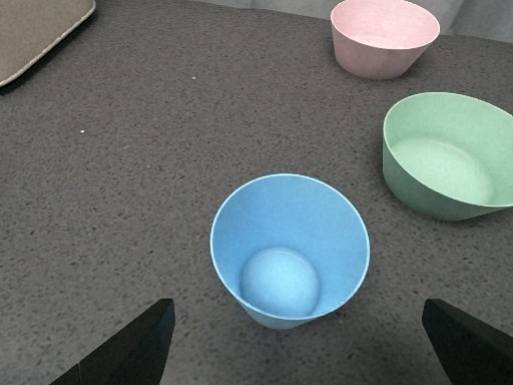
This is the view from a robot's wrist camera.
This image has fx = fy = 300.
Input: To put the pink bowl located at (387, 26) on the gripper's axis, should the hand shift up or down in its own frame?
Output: up
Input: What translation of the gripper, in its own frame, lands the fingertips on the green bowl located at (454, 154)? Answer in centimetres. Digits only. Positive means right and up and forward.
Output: [+16, +2, +18]
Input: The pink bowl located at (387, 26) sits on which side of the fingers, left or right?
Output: right
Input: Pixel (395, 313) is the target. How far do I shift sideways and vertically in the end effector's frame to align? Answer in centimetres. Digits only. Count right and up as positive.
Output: [+8, -6]
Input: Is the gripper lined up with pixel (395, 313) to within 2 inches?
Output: No
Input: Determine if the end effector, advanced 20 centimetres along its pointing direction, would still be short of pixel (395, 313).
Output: No
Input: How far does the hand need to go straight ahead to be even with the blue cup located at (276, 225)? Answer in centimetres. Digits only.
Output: 9
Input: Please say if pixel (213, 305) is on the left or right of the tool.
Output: left
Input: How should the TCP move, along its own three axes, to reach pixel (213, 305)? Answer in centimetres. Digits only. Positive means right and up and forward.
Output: [-4, -6, +8]
